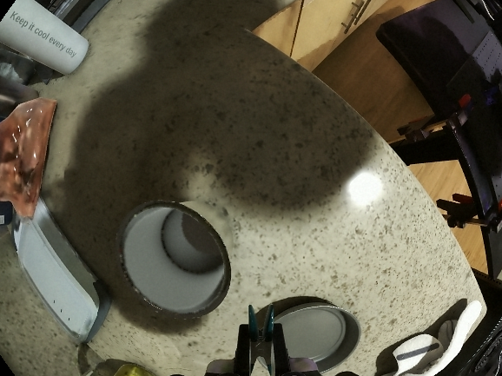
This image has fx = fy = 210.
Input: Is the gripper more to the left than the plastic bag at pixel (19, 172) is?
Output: No
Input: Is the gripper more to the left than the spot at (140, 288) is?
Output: No
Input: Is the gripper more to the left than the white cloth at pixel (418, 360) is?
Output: Yes
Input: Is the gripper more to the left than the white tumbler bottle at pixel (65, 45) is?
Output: No
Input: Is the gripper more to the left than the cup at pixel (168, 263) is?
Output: No
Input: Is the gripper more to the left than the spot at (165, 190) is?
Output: No
